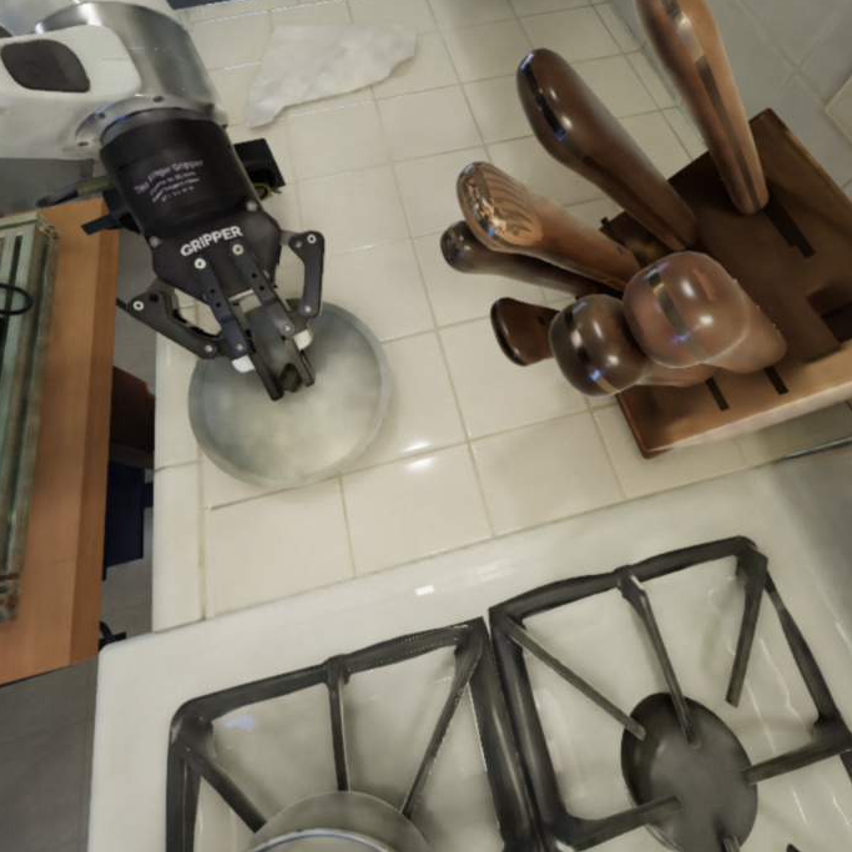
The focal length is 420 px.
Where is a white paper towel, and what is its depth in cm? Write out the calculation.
Location: (313, 60)
Edges: (252, 81), (401, 25)
Size in pixels = sqrt((401 - 252)^2 + (81 - 25)^2) = 159 px
Real size: about 20.8 cm
Depth = focal length * real size / size in pixels = 420 * 20.8 / 159 = 54.9 cm
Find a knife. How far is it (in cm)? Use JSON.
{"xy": [595, 156], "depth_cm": 11.4}
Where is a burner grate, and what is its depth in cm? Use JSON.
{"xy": [472, 655], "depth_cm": 28.9}
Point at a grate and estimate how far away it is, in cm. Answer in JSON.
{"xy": [560, 823], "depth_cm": 26.8}
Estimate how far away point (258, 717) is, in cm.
29.7
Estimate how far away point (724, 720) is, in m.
0.31
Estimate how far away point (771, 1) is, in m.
0.37
